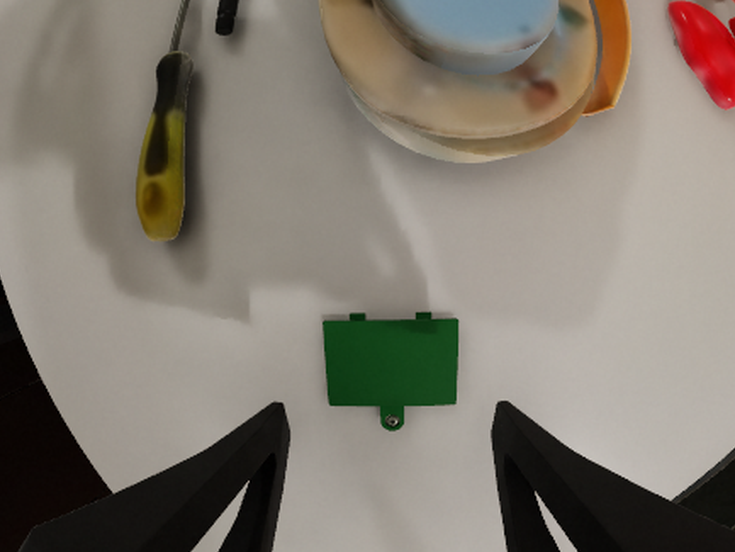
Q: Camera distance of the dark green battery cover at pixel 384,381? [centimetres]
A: 12.9
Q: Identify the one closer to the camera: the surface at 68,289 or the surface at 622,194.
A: surface at 622,194
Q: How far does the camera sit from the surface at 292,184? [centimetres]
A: 12.4
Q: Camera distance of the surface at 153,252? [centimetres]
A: 13.2
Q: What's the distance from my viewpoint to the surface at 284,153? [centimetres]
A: 12.3
